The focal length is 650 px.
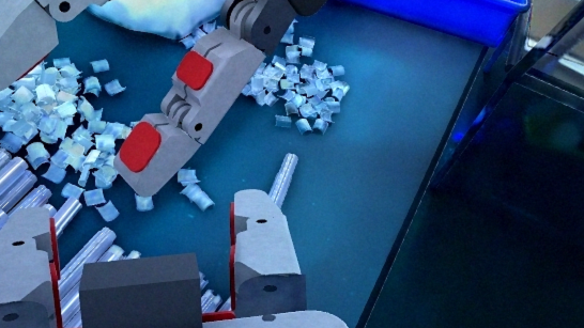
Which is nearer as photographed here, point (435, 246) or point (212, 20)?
point (212, 20)

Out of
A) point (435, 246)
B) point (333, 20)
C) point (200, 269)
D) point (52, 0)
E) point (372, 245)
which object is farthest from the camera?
point (435, 246)

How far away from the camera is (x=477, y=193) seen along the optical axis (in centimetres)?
146.9

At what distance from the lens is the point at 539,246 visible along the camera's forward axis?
142.2cm

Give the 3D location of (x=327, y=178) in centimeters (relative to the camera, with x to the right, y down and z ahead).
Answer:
(2.9, 1.2, 52.4)

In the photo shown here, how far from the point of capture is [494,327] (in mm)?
1265

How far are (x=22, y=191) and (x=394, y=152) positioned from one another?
0.297 meters

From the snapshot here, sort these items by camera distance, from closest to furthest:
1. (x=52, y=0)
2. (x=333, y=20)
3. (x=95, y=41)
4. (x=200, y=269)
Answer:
(x=52, y=0), (x=200, y=269), (x=95, y=41), (x=333, y=20)

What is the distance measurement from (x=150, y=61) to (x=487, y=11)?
13.43 inches

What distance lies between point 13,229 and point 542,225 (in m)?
1.325

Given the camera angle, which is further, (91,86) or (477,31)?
(477,31)

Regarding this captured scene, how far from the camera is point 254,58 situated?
42.6cm

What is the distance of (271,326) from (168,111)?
0.236 m

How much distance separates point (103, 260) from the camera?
419 mm

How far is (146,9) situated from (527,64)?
814 mm

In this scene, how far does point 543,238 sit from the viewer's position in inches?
56.62

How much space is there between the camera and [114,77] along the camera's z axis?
532 millimetres

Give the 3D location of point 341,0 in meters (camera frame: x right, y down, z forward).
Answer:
(0.051, -0.169, 0.672)

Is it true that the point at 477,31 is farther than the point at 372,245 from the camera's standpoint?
Yes

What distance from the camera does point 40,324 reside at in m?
0.245

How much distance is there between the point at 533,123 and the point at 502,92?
20.57 inches

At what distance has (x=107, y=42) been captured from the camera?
554 millimetres

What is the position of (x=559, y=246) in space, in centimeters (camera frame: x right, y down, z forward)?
(58.3, 17.9, 143.7)
